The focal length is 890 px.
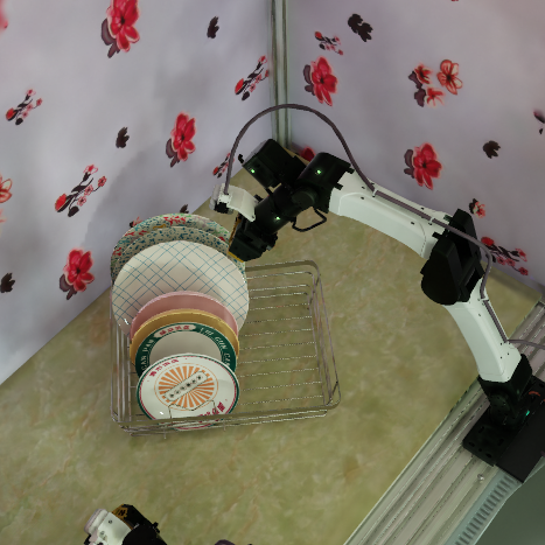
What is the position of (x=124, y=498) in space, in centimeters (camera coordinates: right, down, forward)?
(-26.1, 39.8, 155.1)

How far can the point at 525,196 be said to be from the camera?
1.691m

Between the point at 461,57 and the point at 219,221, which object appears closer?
the point at 461,57

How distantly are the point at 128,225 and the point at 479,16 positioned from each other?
0.760 metres

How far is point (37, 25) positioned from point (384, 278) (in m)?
0.841

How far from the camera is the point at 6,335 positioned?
1.636m

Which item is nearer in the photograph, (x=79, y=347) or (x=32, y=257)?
(x=32, y=257)

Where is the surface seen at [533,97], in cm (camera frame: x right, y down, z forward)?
(44.3, -29.6, 152.9)

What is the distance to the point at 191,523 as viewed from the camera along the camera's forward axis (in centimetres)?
152.1

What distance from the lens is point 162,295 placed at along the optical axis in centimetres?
156.3

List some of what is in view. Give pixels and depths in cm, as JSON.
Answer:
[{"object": "wire dish rack", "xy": [298, 411], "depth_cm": 153.0}]

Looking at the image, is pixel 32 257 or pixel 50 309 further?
pixel 50 309

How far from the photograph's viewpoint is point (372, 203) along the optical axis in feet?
4.445

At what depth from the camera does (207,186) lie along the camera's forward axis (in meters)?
1.928

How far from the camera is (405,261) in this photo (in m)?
1.841

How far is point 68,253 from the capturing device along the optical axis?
1.664 meters

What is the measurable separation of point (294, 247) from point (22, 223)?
0.587 m

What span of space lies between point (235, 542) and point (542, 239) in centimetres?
82.0
